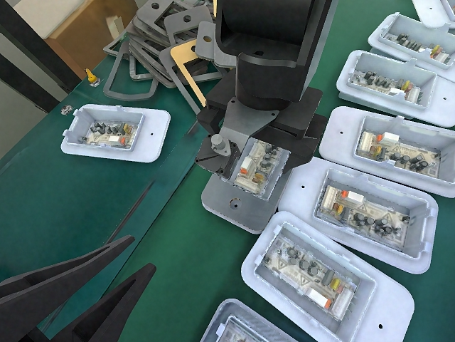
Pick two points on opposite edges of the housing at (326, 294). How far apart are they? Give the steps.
True size ≈ 10.3 cm
Edge pixels: (304, 330), (353, 253)
Size in the image = sqrt((353 - 304)^2 + (330 - 253)^2) = 91 px
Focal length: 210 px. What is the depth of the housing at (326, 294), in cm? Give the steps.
Distance = focal length * true size / size in the image = 210 * 10.3 / 91 = 23.8 cm
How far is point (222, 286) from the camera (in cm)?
27.7
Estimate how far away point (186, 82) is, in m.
0.39
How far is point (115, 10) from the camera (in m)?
1.12
